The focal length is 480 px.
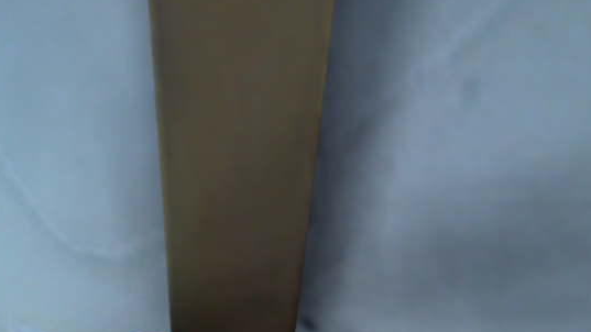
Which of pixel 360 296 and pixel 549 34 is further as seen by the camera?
pixel 360 296

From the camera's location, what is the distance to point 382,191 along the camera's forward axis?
0.092 metres

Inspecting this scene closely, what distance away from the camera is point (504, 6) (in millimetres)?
78

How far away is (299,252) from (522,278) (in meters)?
0.048

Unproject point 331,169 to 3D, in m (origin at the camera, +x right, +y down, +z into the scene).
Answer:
(0.007, 0.001, 0.091)

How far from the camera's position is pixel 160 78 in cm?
6.5

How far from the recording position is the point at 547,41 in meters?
0.079

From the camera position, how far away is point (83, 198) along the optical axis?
9.9 cm

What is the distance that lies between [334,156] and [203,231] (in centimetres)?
2.8

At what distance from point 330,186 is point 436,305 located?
35 mm

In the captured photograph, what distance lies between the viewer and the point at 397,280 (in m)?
0.100

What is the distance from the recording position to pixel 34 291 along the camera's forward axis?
11.1cm

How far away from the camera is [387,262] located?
98 millimetres

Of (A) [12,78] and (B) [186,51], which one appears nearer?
(B) [186,51]

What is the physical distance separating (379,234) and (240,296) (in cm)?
3.0

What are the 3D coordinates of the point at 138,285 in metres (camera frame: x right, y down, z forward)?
(-0.036, 0.027, 0.107)
